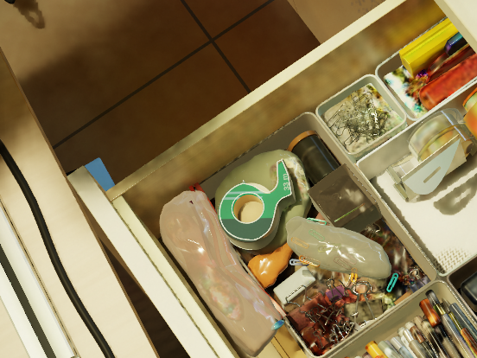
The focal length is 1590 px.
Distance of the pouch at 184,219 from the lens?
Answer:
156cm.
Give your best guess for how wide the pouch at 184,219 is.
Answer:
5cm.
